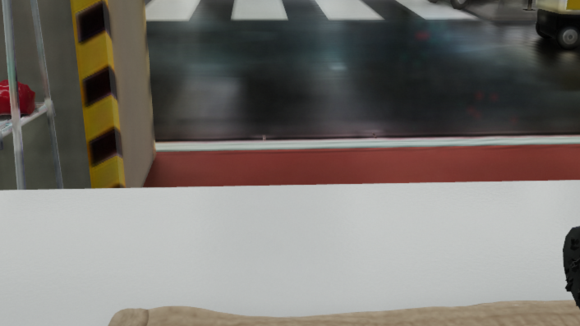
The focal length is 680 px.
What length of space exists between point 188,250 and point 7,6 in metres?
1.39

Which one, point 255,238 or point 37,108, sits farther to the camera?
point 37,108

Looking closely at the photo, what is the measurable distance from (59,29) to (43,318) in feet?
5.74

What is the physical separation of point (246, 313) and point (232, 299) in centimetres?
1.5

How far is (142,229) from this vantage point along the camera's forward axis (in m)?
0.43

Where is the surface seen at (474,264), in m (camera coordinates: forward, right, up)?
(0.386, 0.105, -0.058)

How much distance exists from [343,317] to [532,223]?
0.18m

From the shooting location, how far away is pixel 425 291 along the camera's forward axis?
359mm

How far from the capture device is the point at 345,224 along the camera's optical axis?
0.43 metres

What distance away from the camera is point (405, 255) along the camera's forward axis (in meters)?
0.40

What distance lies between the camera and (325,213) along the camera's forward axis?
450 millimetres

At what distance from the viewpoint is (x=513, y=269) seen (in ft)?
1.25

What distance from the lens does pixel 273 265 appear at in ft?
1.26

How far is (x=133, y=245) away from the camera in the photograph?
0.41m

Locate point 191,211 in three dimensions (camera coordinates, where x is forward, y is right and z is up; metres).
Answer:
(0.452, -0.065, -0.032)

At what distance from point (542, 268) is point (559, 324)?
0.243ft

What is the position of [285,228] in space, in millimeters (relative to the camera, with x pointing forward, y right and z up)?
(428, -3, -41)

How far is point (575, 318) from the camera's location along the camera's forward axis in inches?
12.48

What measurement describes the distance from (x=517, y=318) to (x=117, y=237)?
0.771 ft
